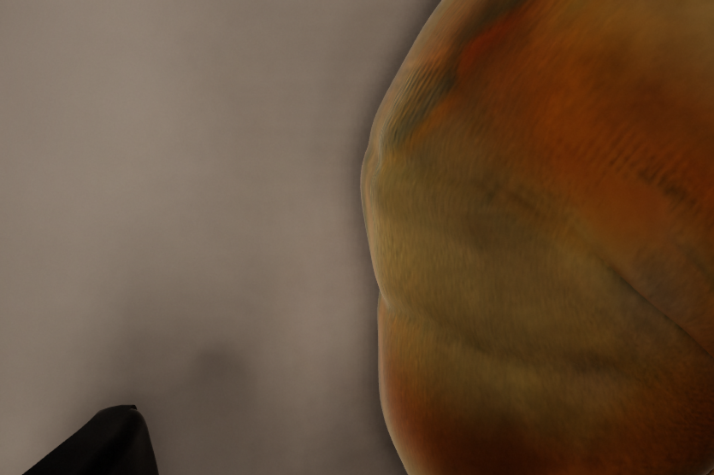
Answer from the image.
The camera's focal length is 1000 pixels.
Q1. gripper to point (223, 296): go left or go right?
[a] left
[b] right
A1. a

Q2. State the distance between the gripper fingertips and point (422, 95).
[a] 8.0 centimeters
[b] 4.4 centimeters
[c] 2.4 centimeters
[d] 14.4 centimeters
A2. b

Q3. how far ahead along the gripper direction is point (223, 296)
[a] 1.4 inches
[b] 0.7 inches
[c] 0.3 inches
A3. a

